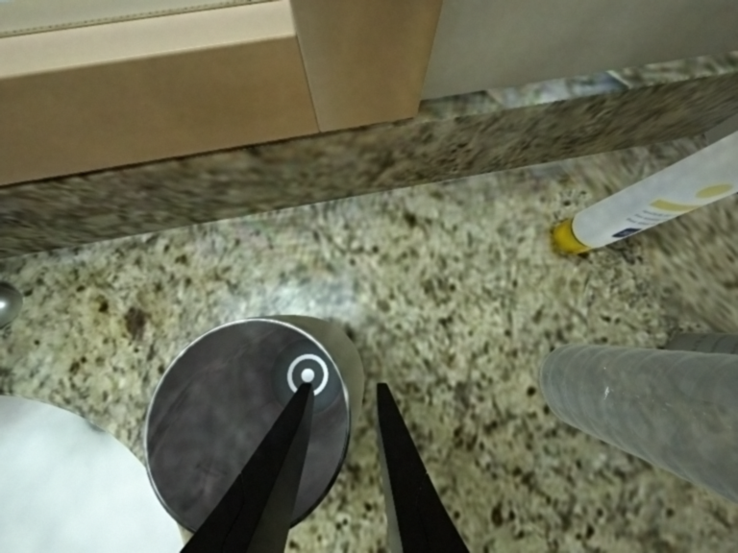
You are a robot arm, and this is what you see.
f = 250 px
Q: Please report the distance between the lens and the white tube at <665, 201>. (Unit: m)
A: Its depth is about 0.145 m.
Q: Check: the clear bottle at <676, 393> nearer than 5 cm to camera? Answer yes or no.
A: no
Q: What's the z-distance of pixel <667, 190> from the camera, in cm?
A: It's 13.9 cm away.
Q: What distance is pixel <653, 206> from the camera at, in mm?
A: Depth: 150 mm.
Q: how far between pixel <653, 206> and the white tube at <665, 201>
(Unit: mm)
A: Straight line: 6 mm.
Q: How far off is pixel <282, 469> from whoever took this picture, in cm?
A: About 7.3 cm from the camera.
